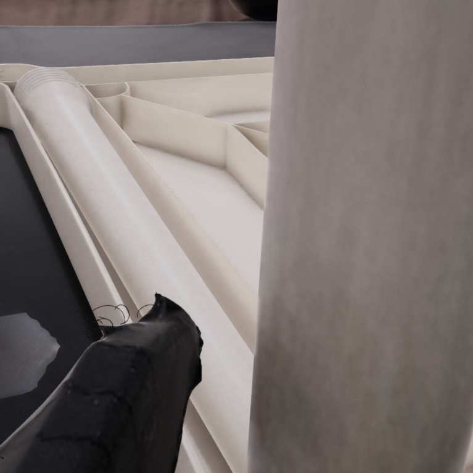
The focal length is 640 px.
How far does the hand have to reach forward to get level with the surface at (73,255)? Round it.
Around 21 cm
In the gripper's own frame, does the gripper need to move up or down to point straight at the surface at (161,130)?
Down
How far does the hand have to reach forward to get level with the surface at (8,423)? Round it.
Around 10 cm
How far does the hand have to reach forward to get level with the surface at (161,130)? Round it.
Around 39 cm
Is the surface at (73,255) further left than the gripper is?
Yep
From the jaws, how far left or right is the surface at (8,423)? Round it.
Left 13 cm
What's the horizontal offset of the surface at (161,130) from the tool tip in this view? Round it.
Left 14 cm
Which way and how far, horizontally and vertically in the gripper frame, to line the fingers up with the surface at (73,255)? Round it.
Left 14 cm, down 9 cm
